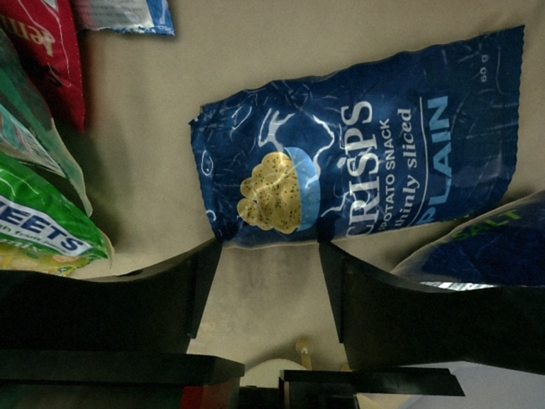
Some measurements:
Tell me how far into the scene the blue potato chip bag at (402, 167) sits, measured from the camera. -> 3.9 inches from the camera.
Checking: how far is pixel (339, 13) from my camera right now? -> It's roughly 3.7 inches from the lens.
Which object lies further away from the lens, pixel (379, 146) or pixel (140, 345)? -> I think pixel (379, 146).
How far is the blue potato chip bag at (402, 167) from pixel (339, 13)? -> Around 3.6 inches.
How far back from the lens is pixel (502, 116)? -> 4.0 inches or so.
